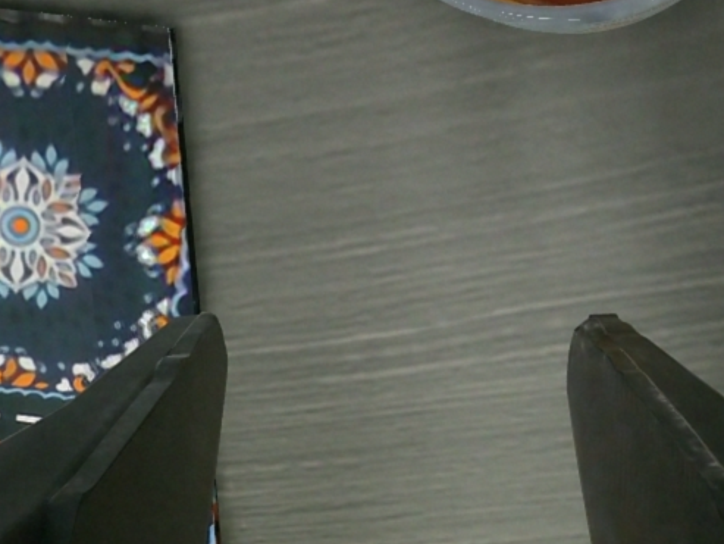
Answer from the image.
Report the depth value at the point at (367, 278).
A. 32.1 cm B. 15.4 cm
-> A. 32.1 cm
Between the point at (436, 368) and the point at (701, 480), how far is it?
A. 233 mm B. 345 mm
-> A. 233 mm
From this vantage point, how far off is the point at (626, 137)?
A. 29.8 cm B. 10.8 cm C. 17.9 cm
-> A. 29.8 cm
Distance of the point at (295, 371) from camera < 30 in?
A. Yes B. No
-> A. Yes
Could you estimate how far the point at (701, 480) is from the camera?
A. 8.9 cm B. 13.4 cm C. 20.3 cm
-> A. 8.9 cm
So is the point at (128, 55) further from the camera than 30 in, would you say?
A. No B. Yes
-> A. No
